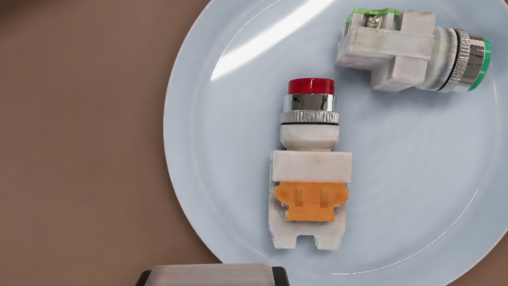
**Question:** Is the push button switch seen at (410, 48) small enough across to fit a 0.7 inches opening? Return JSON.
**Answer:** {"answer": false}

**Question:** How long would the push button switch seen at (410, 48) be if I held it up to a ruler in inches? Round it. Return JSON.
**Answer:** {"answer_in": 3}

